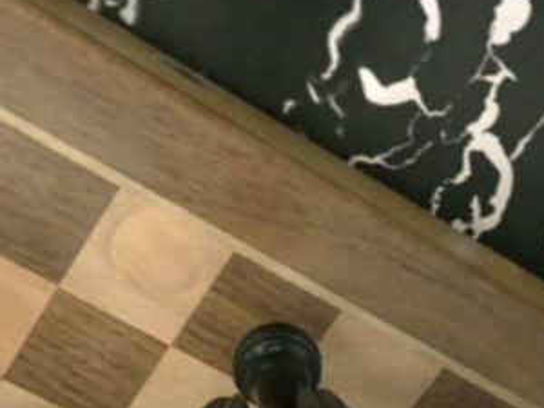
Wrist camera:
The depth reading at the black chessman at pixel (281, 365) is 158 mm.
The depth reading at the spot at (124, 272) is 194 mm.
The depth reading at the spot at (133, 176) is 184 mm.
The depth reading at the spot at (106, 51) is 174 mm.
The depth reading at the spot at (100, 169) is 184 mm.
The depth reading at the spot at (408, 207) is 208 mm.
